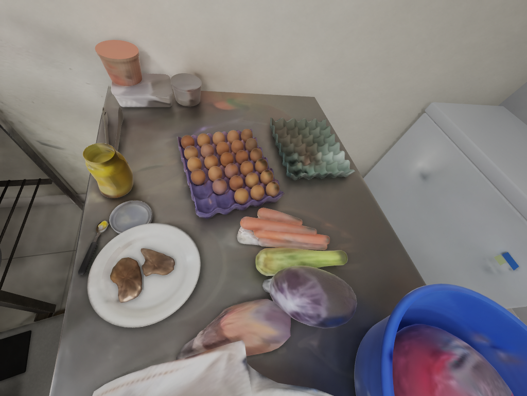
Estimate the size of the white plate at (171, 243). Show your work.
True span ~ 23.1 cm
Opposite edges: (122, 232), (165, 318)
Span in the image = sqrt((165 - 122)**2 + (318 - 232)**2) = 96 px
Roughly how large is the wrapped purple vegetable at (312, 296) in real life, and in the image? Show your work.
True span ~ 19.9 cm
Opposite edges: (269, 278), (354, 313)
Span in the image = sqrt((354 - 269)**2 + (313 - 278)**2) = 92 px
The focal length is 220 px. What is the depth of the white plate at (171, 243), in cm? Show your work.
Depth = focal length * true span / span in the image = 220 * 23.1 / 96 = 52.9 cm
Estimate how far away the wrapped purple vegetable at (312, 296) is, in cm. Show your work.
Depth = focal length * true span / span in the image = 220 * 19.9 / 92 = 47.6 cm
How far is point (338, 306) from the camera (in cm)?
45.9
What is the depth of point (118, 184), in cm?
56.3
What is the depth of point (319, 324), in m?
0.463
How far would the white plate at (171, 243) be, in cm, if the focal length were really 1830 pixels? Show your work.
Depth = focal length * true span / span in the image = 1830 * 23.1 / 96 = 440.3 cm
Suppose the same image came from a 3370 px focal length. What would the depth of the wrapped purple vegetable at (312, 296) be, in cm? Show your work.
Depth = focal length * true span / span in the image = 3370 * 19.9 / 92 = 728.9 cm
